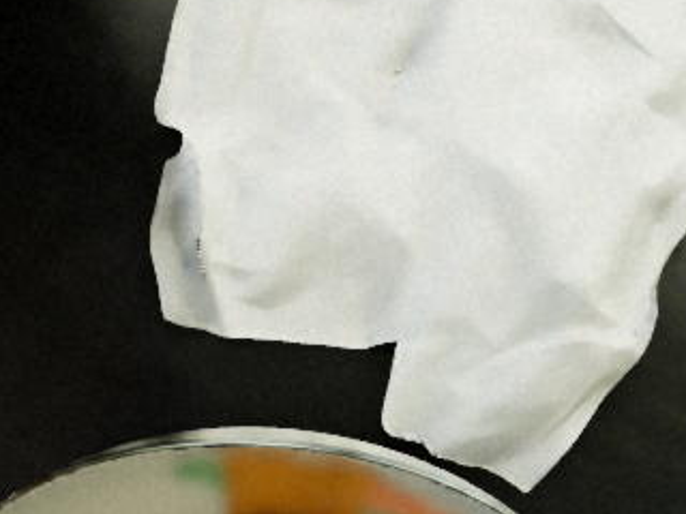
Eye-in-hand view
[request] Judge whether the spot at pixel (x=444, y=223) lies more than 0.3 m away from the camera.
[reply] no
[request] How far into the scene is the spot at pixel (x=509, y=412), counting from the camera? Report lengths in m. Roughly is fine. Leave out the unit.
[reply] 0.12
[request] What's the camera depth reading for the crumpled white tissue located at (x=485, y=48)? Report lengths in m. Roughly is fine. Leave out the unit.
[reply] 0.12
